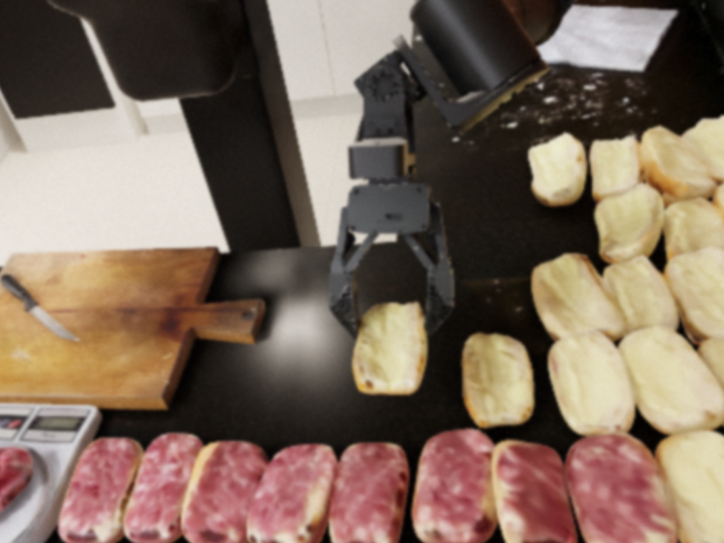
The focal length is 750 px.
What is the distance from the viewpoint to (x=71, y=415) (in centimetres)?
84.5

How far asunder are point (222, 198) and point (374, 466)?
2.647 feet

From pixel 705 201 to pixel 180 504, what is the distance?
0.716 meters

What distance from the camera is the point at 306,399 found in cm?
84.2

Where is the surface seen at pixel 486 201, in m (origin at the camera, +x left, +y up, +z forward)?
(-0.167, 0.093, 1.066)

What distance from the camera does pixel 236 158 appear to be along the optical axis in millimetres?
1349

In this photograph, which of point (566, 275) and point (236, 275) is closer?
point (566, 275)

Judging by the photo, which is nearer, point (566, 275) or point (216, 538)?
point (216, 538)

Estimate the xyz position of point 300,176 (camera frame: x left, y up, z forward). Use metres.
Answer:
(0.126, 0.185, 1.514)

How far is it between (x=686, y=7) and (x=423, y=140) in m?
0.543

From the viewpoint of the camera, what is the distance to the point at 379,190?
74.1cm

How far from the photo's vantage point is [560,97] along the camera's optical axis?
1.232 meters

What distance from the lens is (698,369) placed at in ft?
2.488

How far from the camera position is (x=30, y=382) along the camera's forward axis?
0.888 m

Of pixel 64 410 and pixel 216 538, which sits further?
pixel 64 410

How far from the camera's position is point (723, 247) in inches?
35.40

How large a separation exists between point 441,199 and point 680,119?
36.2 cm
